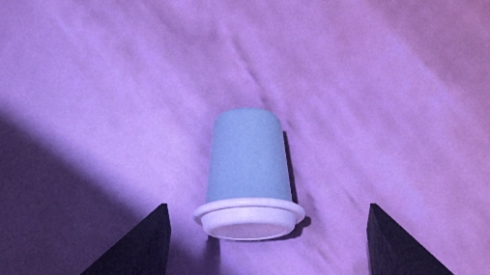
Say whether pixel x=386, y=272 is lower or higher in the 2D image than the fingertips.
Pixel x=386, y=272 is lower in the 2D image.

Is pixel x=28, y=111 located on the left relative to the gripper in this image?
Yes

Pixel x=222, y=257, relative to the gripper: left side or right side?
Going by the photo, left.

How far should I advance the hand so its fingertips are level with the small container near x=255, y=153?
2.9 centimetres or so.

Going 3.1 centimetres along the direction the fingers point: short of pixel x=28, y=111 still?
Yes

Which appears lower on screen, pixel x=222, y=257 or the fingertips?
Pixel x=222, y=257 is lower in the image.

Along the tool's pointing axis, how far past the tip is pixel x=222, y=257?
Around 2.6 centimetres forward.

